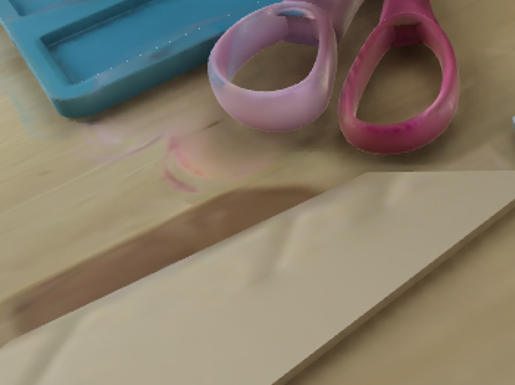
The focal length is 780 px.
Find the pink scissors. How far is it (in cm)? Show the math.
Location: (325, 12)
Opposite edges: (207, 64), (457, 64)
Apparent size = 457 - 207 = 250 px
True size ~ 4.9 cm
Depth = focal length * true size / apparent size = 780 * 4.9 / 250 = 15.3 cm
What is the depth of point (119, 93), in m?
0.17
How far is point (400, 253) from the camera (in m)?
0.12
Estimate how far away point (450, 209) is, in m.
0.13
